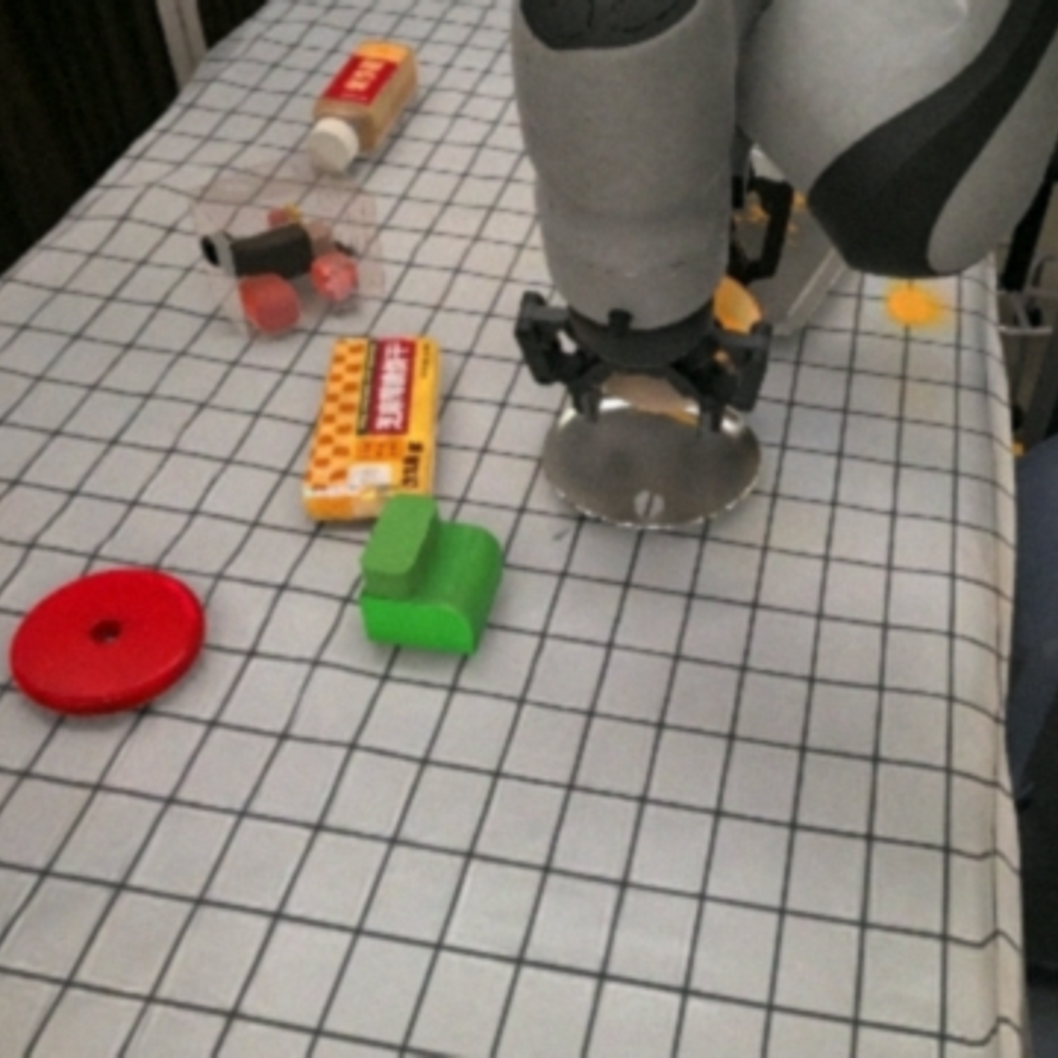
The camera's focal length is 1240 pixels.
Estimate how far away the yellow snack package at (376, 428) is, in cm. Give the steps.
Physical size ≈ 7.5 cm
Edge pixels: (317, 425), (437, 433)
Size in the image = √((437 - 317)² + (433 - 425)²) = 120 px
Depth = focal length · physical size / size in the image = 1240 · 7.5 / 120 = 77.5 cm
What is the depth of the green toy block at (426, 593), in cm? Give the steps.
Physical size ≈ 7.2 cm
Edge pixels: (419, 646), (438, 517)
Size in the image = √((438 - 419)² + (646 - 517)²) = 130 px
Depth = focal length · physical size / size in the image = 1240 · 7.2 / 130 = 68.7 cm
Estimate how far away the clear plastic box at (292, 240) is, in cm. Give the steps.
Physical size ≈ 13.2 cm
Edge pixels: (205, 272), (375, 212)
Size in the image = √((375 - 205)² + (272 - 212)²) = 180 px
Depth = focal length · physical size / size in the image = 1240 · 13.2 / 180 = 90.9 cm
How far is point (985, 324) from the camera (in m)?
0.948
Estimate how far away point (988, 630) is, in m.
0.733
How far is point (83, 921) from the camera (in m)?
0.567
